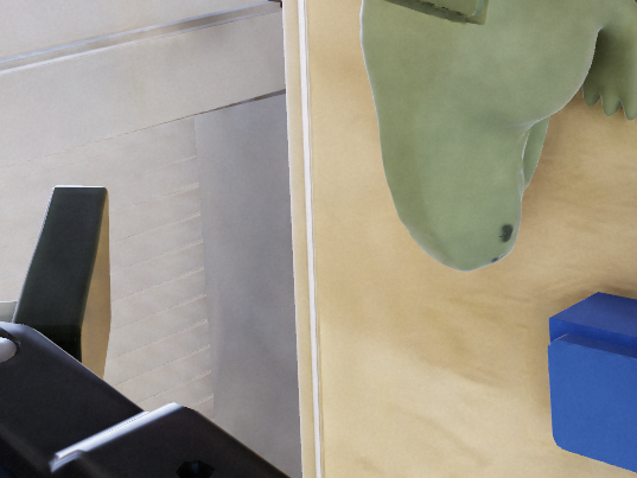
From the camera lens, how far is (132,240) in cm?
158.2

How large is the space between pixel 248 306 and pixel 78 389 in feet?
5.396

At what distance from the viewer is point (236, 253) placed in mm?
1706

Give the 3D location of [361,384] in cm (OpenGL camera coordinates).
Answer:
(1.2, -4.3, -35.9)

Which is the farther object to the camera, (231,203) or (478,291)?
(231,203)

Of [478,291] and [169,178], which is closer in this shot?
[478,291]

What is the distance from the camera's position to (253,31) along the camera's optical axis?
162.7 centimetres

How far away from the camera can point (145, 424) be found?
0.097 meters

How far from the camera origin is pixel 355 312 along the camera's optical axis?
35.2cm

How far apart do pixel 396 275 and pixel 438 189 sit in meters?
0.086

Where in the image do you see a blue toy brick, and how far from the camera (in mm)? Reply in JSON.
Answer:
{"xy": [607, 390], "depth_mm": 264}

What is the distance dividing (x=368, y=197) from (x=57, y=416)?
23.6 cm

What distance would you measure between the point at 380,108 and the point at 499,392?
0.104m

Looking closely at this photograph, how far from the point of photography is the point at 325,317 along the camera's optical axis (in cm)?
36.2

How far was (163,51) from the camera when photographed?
1.527m

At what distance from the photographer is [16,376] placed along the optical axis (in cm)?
10.8

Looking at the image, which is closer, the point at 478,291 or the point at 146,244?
the point at 478,291

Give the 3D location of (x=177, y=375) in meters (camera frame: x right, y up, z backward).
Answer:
(-0.198, -0.192, -1.695)
